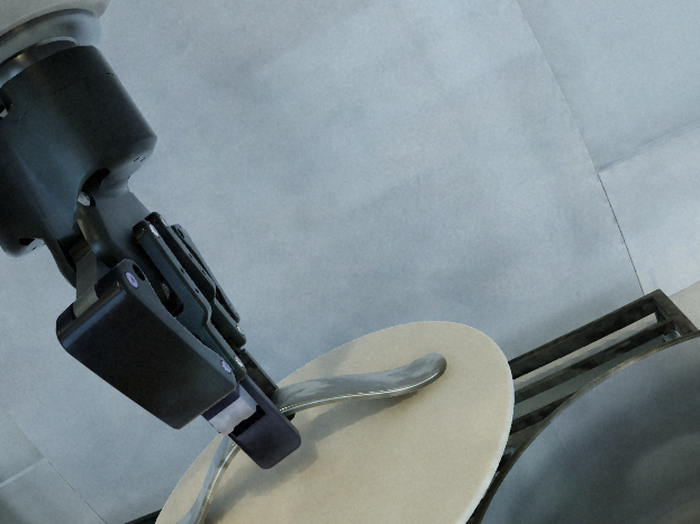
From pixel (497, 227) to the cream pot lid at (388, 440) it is 0.319 m.
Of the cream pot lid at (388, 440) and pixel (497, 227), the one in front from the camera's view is the cream pot lid at (388, 440).
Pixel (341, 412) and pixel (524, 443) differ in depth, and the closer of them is pixel (524, 443).
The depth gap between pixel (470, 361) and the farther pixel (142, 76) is 0.248 m.
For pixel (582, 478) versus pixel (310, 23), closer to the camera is pixel (582, 478).
